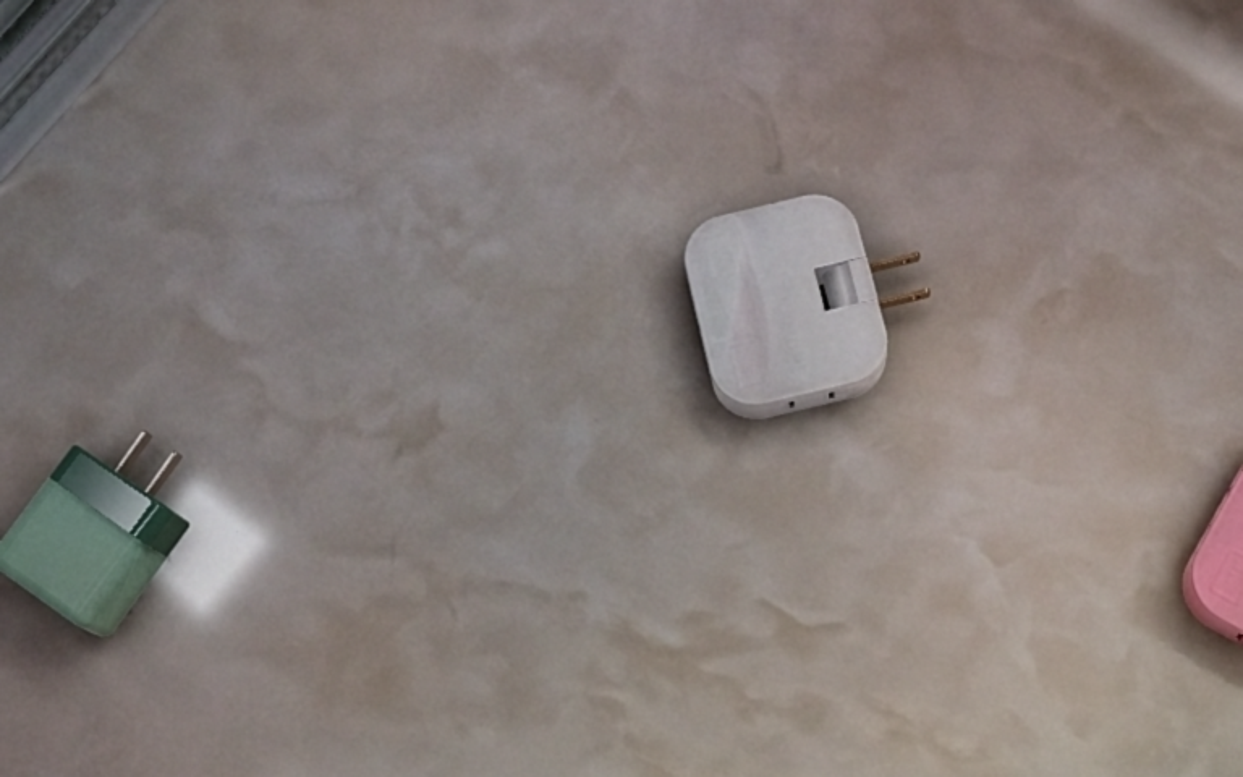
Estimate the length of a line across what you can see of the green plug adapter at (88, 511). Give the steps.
Physical span ≈ 4.4 cm
Opposite edges: (46, 480), (162, 564)
Apparent span = sqrt((162 - 46)^2 + (564 - 480)^2) = 143 px
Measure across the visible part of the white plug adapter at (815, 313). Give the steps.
Physical span ≈ 6.7 cm
Opposite edges: (788, 199), (836, 401)
Apparent span = sqrt((836 - 788)^2 + (401 - 199)^2) = 208 px
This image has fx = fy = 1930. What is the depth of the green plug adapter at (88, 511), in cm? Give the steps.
Depth = focal length * physical span / apparent span = 1930 * 4.4 / 143 = 59.4 cm
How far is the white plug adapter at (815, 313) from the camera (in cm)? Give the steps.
Depth = focal length * physical span / apparent span = 1930 * 6.7 / 208 = 62.2 cm
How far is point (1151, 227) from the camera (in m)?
0.619
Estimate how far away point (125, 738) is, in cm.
60.6
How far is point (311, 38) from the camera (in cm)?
67.2
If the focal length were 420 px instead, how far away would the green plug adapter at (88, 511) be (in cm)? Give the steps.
Depth = focal length * physical span / apparent span = 420 * 4.4 / 143 = 12.9 cm
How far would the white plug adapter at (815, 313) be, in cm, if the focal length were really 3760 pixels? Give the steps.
Depth = focal length * physical span / apparent span = 3760 * 6.7 / 208 = 121.1 cm
